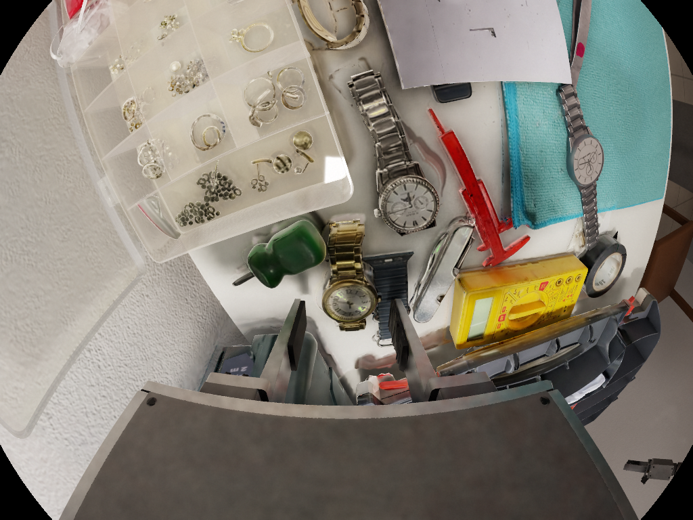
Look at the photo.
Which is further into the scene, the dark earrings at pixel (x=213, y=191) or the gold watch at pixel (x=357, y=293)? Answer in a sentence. Between the dark earrings at pixel (x=213, y=191) and the gold watch at pixel (x=357, y=293), the object deeper in the scene is the gold watch.
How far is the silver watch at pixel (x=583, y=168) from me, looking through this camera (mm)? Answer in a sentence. The z-distance from the camera to the silver watch at pixel (x=583, y=168) is 131mm.
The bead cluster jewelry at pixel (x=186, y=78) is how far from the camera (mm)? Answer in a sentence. The bead cluster jewelry at pixel (x=186, y=78) lies at roughly 113mm from the camera.
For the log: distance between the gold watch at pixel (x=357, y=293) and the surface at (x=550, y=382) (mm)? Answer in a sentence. The gold watch at pixel (x=357, y=293) and the surface at (x=550, y=382) are 134mm apart.
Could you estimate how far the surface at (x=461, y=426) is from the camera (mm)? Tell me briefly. The depth at the surface at (x=461, y=426) is 69mm.
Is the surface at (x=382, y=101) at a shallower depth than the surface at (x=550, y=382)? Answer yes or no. No.
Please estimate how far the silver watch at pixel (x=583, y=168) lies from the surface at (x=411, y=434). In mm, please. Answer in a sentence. The direct distance between the silver watch at pixel (x=583, y=168) and the surface at (x=411, y=434) works out to 197mm.
